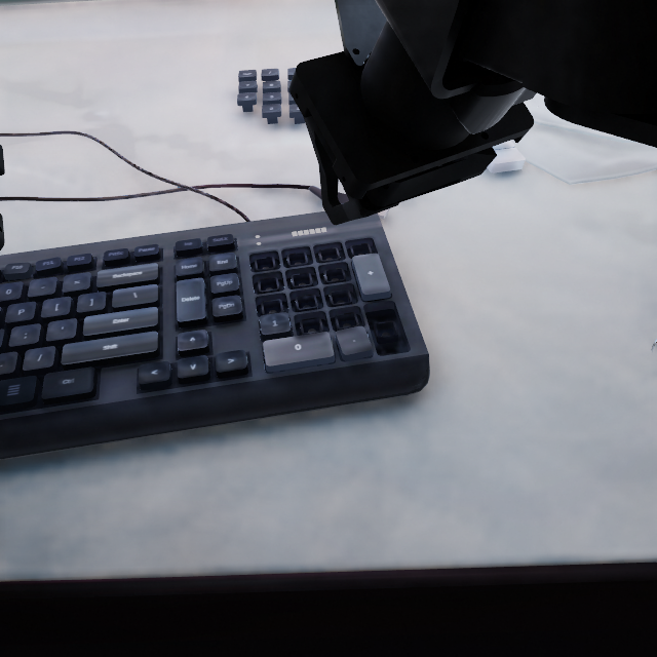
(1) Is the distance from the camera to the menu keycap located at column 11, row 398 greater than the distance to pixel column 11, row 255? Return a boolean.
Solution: false
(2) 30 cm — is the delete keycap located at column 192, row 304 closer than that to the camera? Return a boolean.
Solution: false
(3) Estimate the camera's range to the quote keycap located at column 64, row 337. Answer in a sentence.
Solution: The distance between the lens and the quote keycap located at column 64, row 337 is 38.5 cm.
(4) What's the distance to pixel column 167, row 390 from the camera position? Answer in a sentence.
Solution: The camera is separated from pixel column 167, row 390 by 36.1 cm.
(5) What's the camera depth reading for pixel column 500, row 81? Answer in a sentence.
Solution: The z-distance from the camera to pixel column 500, row 81 is 28.2 cm.
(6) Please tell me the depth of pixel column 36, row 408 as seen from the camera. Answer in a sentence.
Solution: From the viewpoint of this photo, pixel column 36, row 408 is 35.6 cm away.
